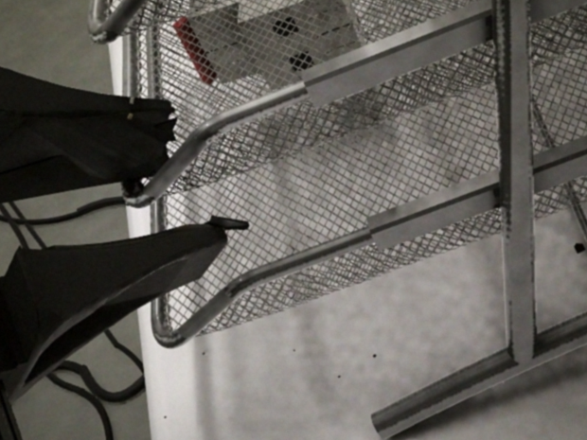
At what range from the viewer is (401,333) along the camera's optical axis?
426 millimetres

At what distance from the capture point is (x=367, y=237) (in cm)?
35.2

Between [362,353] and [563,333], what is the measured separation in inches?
3.17

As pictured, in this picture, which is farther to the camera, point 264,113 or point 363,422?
point 363,422

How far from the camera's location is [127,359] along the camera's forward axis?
5.348 ft

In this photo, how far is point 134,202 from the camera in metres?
0.36

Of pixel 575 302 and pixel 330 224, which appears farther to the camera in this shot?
pixel 330 224

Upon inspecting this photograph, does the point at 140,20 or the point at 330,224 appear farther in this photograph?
the point at 330,224

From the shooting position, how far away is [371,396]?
411 millimetres

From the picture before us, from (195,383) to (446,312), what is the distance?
97 millimetres

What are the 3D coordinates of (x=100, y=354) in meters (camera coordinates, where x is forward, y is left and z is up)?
(1.657, 0.265, -0.185)

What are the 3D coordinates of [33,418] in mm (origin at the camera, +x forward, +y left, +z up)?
(1615, 348, -266)

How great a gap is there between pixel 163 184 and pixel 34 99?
0.05 metres

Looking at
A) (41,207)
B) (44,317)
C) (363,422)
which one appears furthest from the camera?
(41,207)

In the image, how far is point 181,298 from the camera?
48.5cm

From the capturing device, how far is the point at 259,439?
41.6cm

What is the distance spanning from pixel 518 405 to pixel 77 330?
0.15 m

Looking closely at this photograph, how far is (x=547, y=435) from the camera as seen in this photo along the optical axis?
0.37 meters

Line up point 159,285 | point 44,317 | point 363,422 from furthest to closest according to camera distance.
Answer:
point 363,422 → point 159,285 → point 44,317

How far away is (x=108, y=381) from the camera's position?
5.288 ft

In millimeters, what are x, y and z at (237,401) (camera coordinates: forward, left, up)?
(433, 20, -65)

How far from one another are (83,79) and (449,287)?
187.0cm

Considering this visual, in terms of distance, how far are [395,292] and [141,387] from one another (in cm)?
116.7
